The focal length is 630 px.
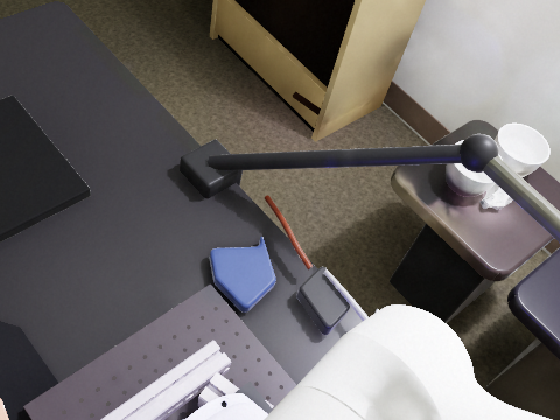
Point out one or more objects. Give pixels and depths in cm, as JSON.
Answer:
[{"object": "blue block", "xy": [235, 265], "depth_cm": 97.6}]

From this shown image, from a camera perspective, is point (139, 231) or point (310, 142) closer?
point (139, 231)

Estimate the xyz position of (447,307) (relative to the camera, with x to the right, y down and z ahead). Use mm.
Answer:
(459, 267, 1736)

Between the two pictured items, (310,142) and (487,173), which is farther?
(310,142)

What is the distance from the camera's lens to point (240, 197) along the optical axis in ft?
3.54

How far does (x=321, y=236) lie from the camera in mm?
1961

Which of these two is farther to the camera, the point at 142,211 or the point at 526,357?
the point at 526,357

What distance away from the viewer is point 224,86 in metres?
2.26

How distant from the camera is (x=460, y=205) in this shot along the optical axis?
1535 millimetres

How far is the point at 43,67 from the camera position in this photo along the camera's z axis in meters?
1.18

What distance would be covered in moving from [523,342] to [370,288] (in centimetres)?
47.4

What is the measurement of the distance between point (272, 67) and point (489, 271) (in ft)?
3.58

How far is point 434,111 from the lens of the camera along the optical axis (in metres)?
2.17

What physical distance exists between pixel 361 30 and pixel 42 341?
131.3 centimetres

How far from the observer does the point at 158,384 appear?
819mm

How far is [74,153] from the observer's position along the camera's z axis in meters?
1.07

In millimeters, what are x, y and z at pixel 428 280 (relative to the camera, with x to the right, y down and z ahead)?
(410, 195, 1746)

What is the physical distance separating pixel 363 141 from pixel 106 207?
1.35 metres
